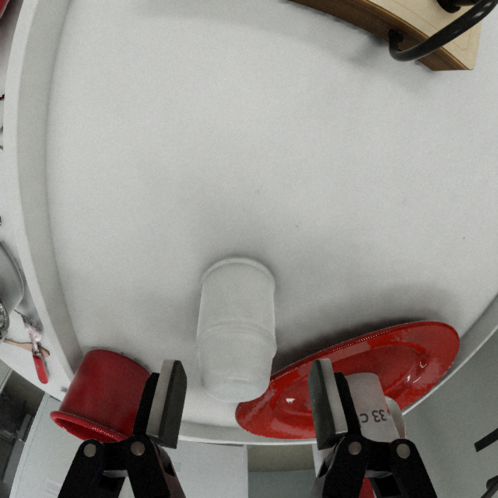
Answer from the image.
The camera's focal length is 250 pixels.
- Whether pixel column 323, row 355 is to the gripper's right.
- Yes.
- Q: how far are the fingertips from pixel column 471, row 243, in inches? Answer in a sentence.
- The straight-line distance between the gripper tips and pixel column 471, row 243 is 7.4 inches.
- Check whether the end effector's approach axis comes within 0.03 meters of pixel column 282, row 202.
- No.
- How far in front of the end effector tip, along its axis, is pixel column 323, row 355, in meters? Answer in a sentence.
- Pixel column 323, row 355 lies ahead of the gripper tips, along the gripper axis, by 0.031 meters.
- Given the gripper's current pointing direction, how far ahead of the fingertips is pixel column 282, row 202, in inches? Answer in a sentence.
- Looking down the gripper's axis, the fingertips are behind pixel column 282, row 202 by 2.2 inches.
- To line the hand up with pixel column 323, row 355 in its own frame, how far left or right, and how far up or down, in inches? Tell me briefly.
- Move 2.1 inches to the right and 1.7 inches down.
